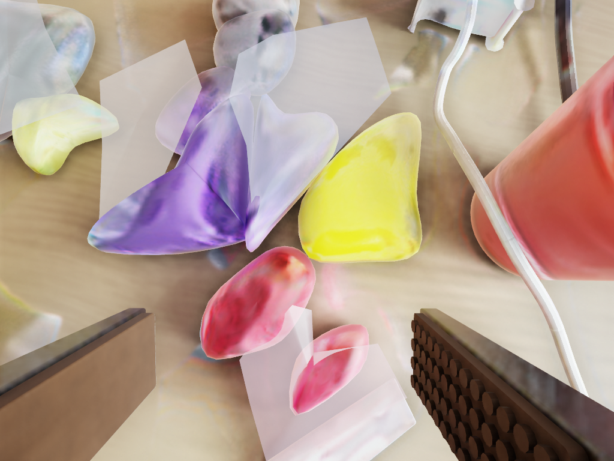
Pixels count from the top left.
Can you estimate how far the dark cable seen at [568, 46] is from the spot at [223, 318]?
17.1 cm

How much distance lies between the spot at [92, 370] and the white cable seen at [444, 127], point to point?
12.7 cm

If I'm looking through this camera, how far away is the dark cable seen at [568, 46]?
13.9 cm

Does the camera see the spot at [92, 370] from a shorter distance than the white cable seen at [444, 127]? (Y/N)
Y

